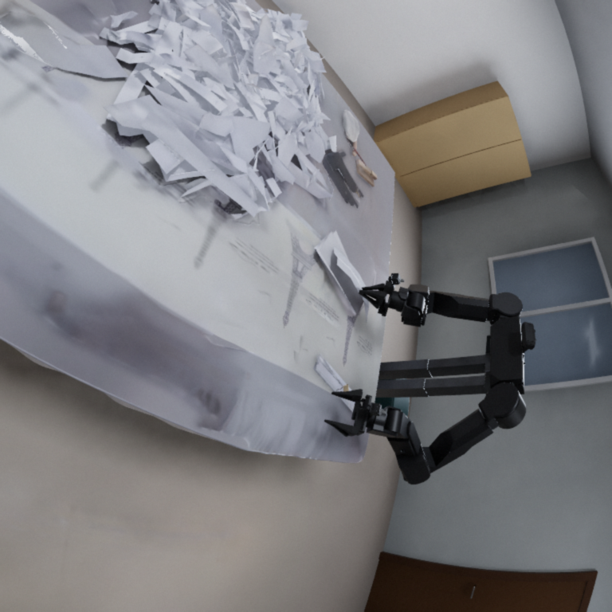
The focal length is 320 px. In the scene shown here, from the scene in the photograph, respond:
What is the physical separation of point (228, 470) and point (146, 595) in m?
0.815

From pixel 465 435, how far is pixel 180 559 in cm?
138.8

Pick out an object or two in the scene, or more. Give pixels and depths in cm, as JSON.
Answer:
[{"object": "bent paper strip", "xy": [308, 186], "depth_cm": 101.9}, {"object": "white paper scrap", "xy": [284, 151], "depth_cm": 92.6}]

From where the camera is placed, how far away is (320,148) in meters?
1.018

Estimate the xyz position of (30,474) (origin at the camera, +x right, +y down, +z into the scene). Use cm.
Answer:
(-101.4, 62.1, 73.1)

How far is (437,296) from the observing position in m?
1.187

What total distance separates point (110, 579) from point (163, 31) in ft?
6.621

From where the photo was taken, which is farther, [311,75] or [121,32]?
[311,75]

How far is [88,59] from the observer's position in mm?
456

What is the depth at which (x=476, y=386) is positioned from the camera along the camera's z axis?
103.6 cm

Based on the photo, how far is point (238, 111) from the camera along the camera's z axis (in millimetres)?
729

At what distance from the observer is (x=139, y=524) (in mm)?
1008

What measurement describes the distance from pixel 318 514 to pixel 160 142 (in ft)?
7.334

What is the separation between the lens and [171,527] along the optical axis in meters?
1.114

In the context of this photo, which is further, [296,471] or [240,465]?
[296,471]

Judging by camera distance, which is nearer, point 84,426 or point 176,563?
point 84,426

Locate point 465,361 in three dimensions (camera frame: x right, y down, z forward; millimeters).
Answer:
(629, 218, 1126)

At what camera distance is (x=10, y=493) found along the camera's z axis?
642 millimetres
